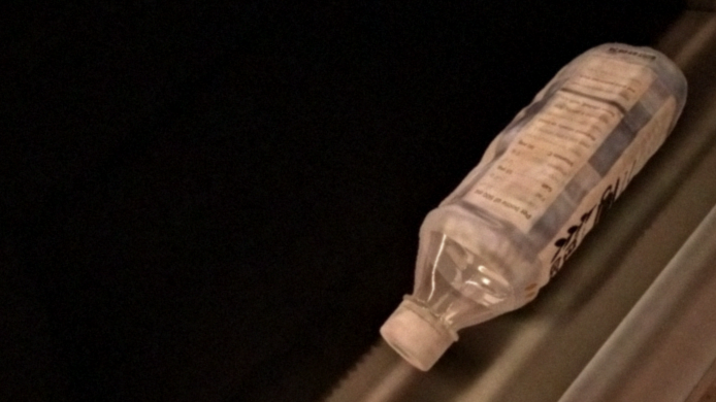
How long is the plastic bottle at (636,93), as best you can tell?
173 millimetres
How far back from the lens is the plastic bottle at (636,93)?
219 millimetres
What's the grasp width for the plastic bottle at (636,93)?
65 millimetres
